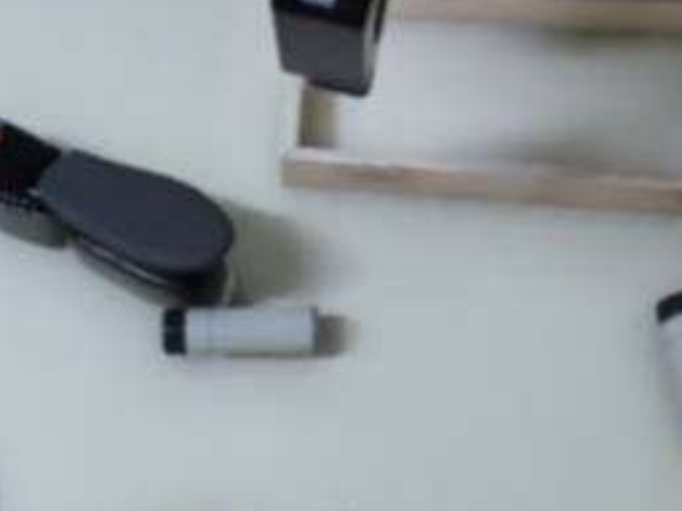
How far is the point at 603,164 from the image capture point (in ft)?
1.782

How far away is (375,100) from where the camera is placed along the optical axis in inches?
21.83

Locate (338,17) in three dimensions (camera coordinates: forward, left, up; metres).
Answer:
(0.348, 0.001, 0.064)

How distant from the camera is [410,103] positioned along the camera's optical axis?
0.554m

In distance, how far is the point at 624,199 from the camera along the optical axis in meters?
0.527

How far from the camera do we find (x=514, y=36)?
0.570 metres

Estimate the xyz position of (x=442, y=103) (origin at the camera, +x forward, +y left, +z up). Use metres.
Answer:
(0.554, -0.042, 0.065)

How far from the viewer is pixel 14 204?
492mm

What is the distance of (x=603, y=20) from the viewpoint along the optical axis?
566 mm

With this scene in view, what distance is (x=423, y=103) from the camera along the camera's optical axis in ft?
1.818

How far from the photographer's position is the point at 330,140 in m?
0.545

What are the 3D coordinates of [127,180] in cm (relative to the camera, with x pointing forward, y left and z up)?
(48.4, 8.1, 2.8)
